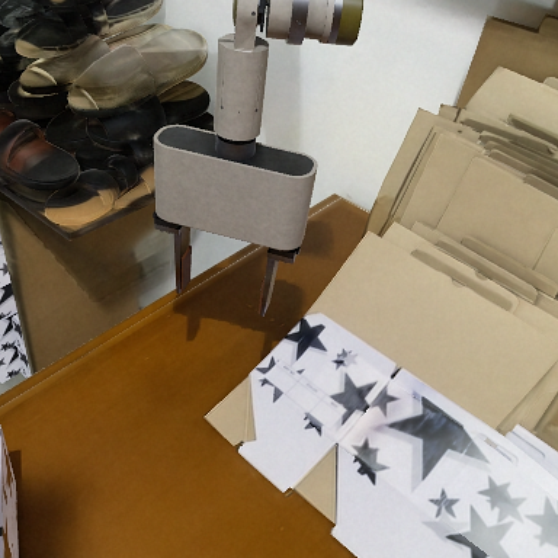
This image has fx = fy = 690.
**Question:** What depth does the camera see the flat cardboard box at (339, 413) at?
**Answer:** 804 mm

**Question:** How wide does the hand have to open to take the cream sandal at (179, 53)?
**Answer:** 99 mm

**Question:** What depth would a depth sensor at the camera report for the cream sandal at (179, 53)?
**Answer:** 1265 mm

